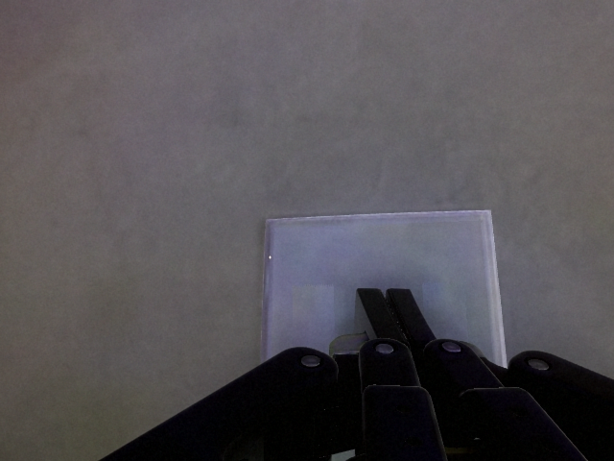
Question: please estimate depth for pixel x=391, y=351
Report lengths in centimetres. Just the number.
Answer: 12.4

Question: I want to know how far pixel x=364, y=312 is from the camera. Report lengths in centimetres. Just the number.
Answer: 15.4

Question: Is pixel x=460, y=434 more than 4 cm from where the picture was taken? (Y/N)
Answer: Y

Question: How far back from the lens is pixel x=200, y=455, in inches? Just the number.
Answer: 3.5

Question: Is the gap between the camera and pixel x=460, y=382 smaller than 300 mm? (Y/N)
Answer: Y

